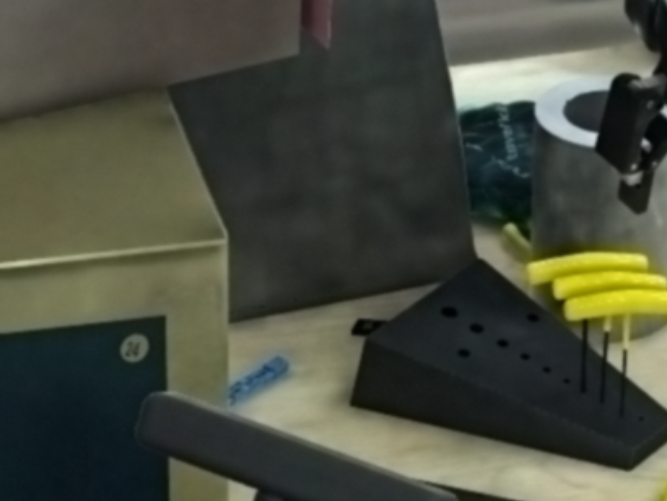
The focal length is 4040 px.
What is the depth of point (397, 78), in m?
2.683
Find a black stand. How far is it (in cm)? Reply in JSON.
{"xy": [524, 397], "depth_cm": 261.8}
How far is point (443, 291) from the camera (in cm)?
269.4
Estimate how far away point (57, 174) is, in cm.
223.5
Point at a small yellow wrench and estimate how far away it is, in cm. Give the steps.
Pixel: (625, 261)
Endpoints: (525, 272), (647, 259)
Size in the image = √((647 - 525)² + (272 - 259)²) = 123 px
Real size ≈ 7.9 cm
Distance from the camera = focal length × real size / size in the image = 4040 × 7.9 / 123 = 259.5 cm
